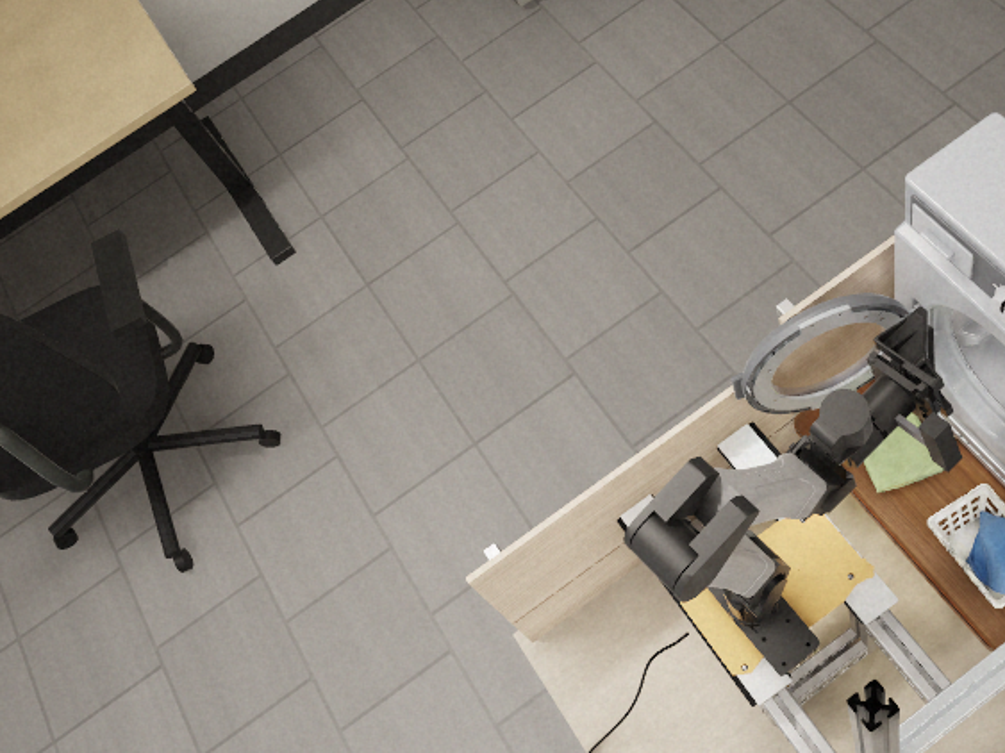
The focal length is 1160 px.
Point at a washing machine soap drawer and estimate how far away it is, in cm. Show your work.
Pixel: (938, 234)
Edge pixels: (912, 215), (972, 268)
Apparent span = √((972 - 912)² + (268 - 215)²) = 80 px
Real span ≈ 10.0 cm
Depth = focal length × real span / apparent span = 1160 × 10.0 / 80 = 145.0 cm
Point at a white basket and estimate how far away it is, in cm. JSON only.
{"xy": [952, 543], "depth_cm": 162.7}
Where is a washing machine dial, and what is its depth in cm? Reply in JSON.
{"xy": [1004, 307], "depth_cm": 130.7}
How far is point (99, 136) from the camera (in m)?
2.665
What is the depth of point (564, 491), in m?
2.758
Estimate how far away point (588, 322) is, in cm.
297.0
